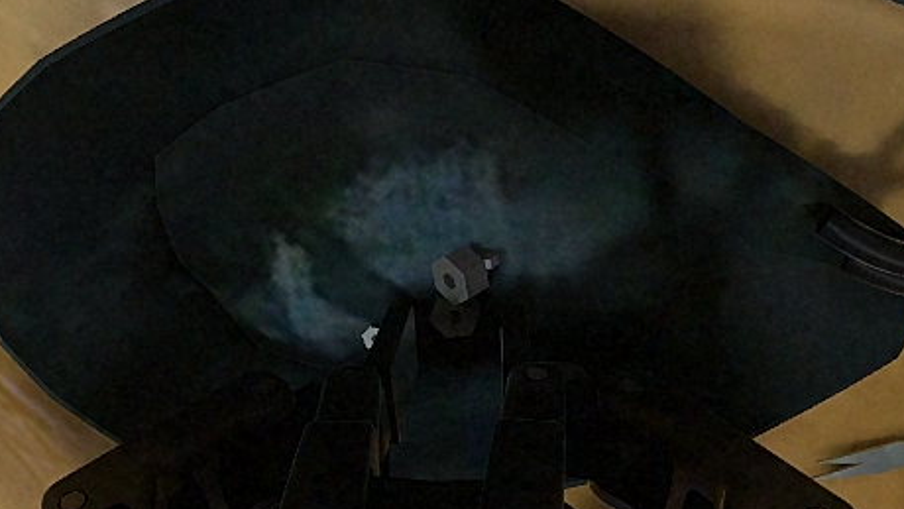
the point at x=386, y=285 left or right of hand: left
sideways alignment to the point at x=678, y=203: right 6.2 cm
left-right and up-down from the gripper axis to the point at x=726, y=274: right 8.0 cm / up 1.6 cm
TCP to the point at x=726, y=274 along tool axis: 0.8 cm
the point at x=678, y=203 forward distance from tips along the tool axis: 0.6 cm
the point at x=386, y=285 depth along approach from the gripper tips: 0.9 cm
